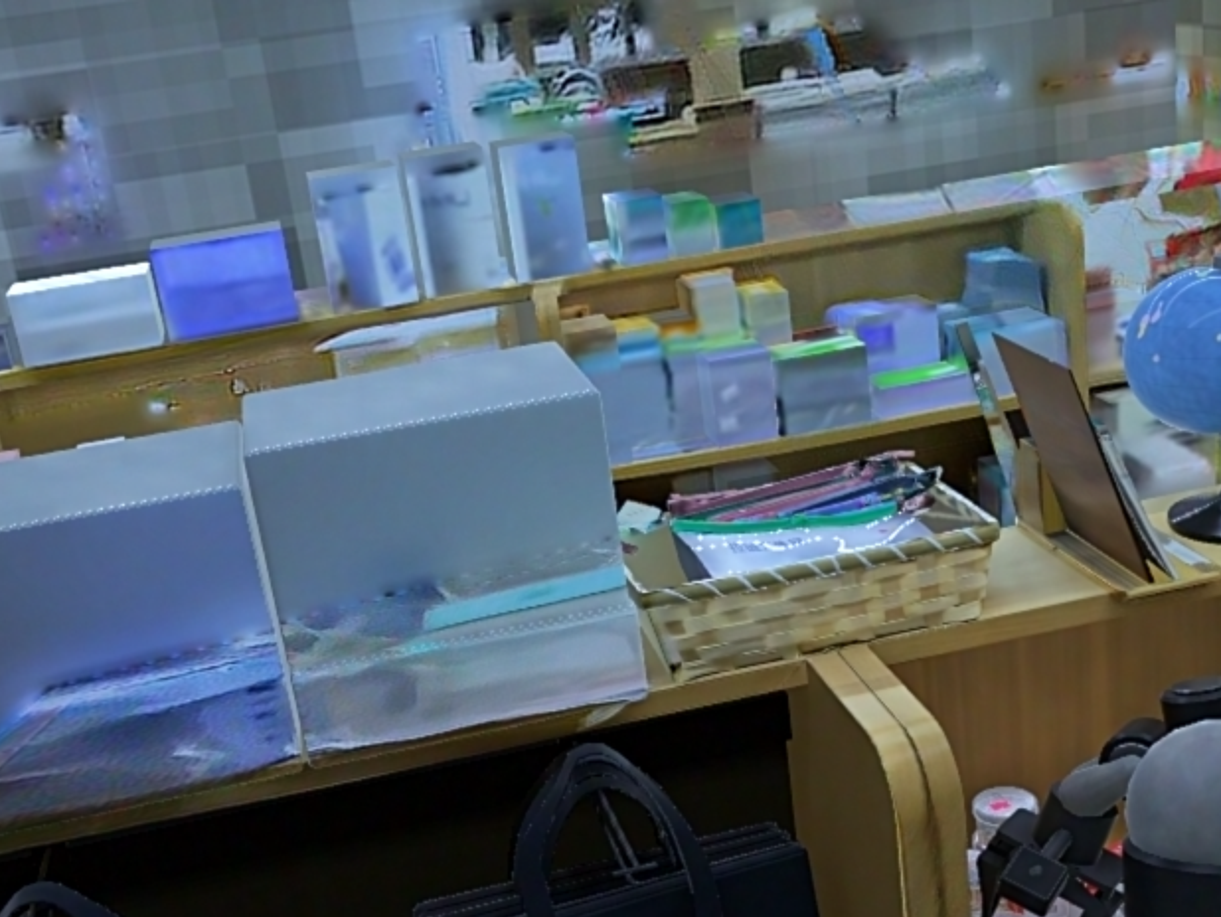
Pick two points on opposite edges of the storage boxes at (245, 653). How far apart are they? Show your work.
Real size ≈ 29.3 cm
Endpoints: (198, 427), (272, 778)
Size in the image = sqrt((272 - 198)^2 + (778 - 427)^2) = 359 px
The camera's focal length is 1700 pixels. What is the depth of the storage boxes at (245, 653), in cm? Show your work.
Depth = focal length * real size / size in the image = 1700 * 29.3 / 359 = 138.7 cm
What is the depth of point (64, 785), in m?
1.282
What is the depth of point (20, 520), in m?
1.224
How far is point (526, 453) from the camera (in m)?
1.288
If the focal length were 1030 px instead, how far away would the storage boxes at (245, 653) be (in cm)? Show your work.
Depth = focal length * real size / size in the image = 1030 * 29.3 / 359 = 84.1 cm
